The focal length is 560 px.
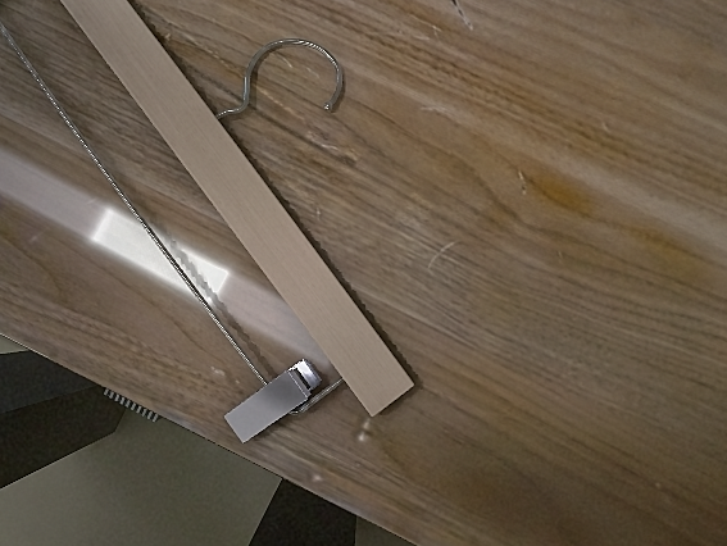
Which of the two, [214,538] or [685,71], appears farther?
[214,538]

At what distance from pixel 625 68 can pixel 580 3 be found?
43 millimetres

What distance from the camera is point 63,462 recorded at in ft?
3.797

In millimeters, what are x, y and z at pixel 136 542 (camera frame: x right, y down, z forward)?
(-473, 563, 1146)

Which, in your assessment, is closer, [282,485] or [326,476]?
[326,476]

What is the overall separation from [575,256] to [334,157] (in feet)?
0.462

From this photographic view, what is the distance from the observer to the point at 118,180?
12.17 inches

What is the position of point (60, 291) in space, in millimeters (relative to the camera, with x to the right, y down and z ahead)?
(-166, 10, 306)

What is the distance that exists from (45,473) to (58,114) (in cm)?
110.5

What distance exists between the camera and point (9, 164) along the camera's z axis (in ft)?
1.018

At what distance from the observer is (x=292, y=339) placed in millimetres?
303

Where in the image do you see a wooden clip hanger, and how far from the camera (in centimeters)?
(204,136), 29.6 centimeters

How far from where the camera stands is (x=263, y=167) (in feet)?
1.013

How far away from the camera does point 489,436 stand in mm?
299

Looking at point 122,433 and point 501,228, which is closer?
point 501,228

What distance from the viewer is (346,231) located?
30.6cm

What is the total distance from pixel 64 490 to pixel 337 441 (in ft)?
3.652

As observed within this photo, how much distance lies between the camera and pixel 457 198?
12.07 inches
